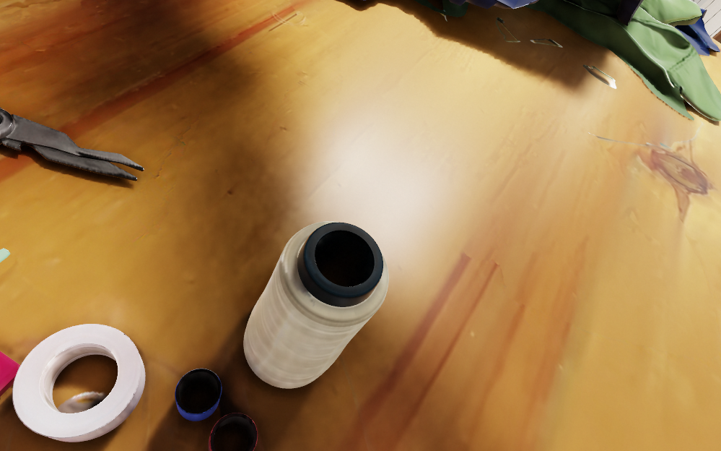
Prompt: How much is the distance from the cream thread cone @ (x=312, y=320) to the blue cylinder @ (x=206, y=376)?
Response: That's roughly 0.10 metres.

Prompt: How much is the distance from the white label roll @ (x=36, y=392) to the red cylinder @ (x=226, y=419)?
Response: That's roughly 0.09 metres.

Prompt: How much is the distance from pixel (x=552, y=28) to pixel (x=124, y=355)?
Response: That's roughly 0.67 metres.

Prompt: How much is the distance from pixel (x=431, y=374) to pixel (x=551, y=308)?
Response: That's roughly 0.13 metres.

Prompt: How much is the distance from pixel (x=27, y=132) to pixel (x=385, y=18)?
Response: That's roughly 0.37 metres.

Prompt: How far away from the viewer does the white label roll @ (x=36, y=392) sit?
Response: 0.20 metres or so.

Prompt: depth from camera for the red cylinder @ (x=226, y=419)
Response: The red cylinder @ (x=226, y=419) sits about 0.22 metres away.

